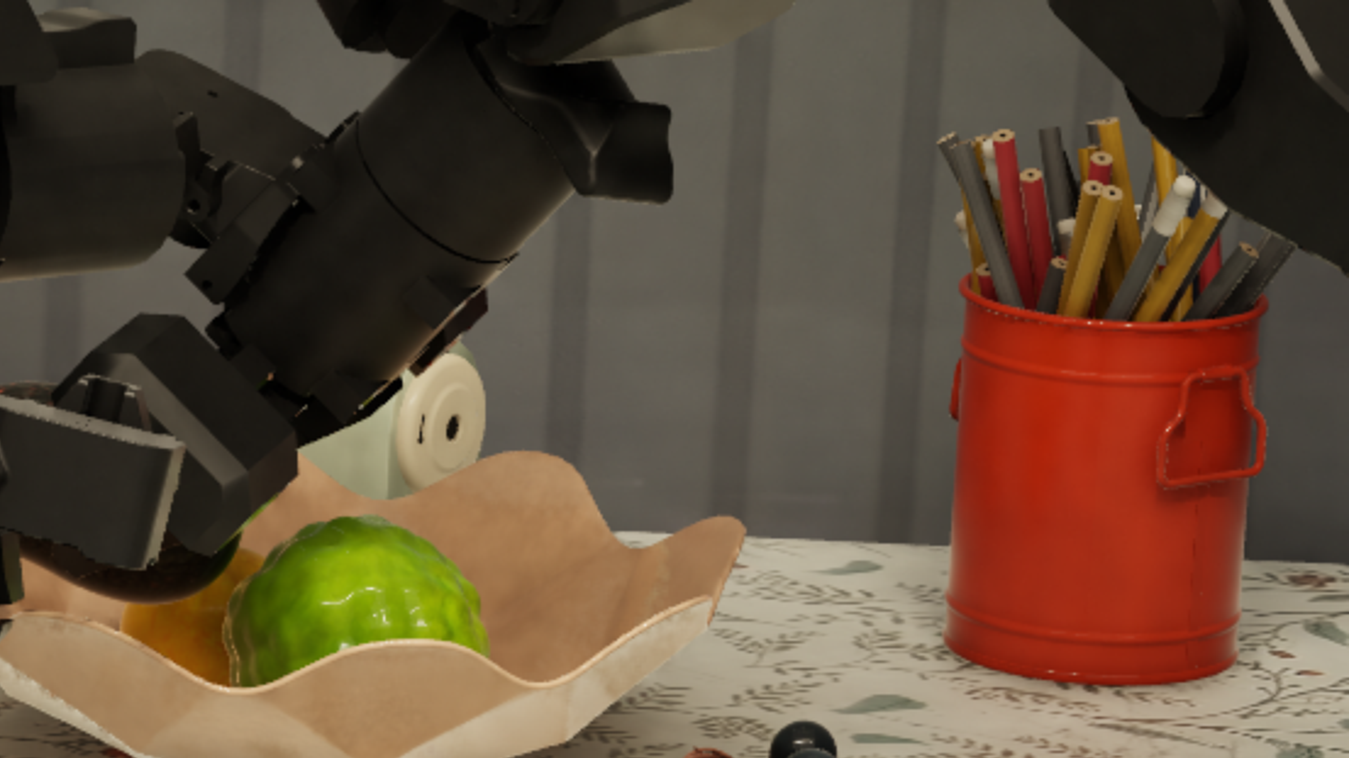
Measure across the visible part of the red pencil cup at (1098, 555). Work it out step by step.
Actual size ~ 11.4 cm
Opposite edges: (1090, 684), (1114, 322)
Size in pixels = sqrt((1114 - 1090)**2 + (684 - 322)**2) = 363 px
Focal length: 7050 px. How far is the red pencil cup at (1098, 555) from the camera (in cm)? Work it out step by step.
Depth = focal length * actual size / size in pixels = 7050 * 11.4 / 363 = 221.4 cm
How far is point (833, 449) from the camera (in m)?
2.384
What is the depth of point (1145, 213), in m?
2.218
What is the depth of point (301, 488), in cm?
214.7
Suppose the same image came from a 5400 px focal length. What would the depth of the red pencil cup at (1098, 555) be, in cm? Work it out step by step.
Depth = focal length * actual size / size in pixels = 5400 * 11.4 / 363 = 169.6 cm
